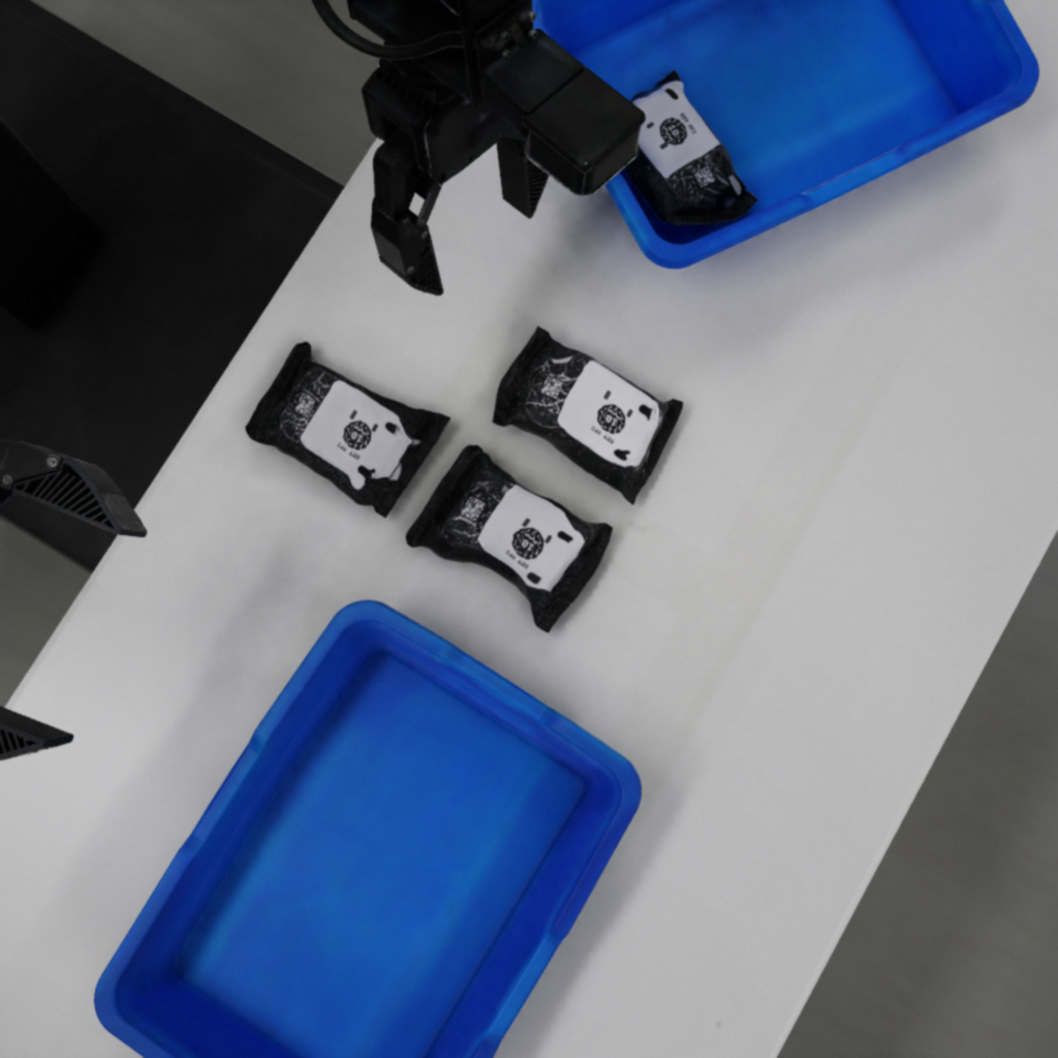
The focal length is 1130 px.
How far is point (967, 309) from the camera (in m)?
0.865
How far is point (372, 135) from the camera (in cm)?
167.4
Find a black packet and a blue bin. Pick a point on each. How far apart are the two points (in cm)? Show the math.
Black packet: at (697, 172), depth: about 83.6 cm
Blue bin: at (348, 850), depth: about 80.1 cm
Difference across the image: about 55.5 cm
Depth difference = 83.6 - 80.1 = 3.5 cm
Total distance = sqrt(difference across the image^2 + depth difference^2) = sqrt(55.5^2 + 3.5^2) = 55.6 cm
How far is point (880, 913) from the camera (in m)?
1.532
